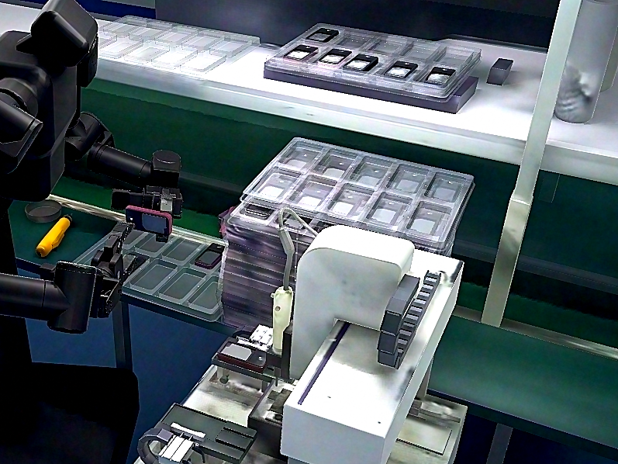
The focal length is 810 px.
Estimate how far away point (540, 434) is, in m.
1.704
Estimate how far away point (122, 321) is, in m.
2.591
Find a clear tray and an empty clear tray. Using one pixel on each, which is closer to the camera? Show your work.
Clear tray: pixel (438, 195), depth ≈ 183.0 cm
Empty clear tray: pixel (136, 47), depth ≈ 218.6 cm
Comparison: 183.0 < 218.6
Closer: clear tray
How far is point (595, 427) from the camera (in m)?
1.684
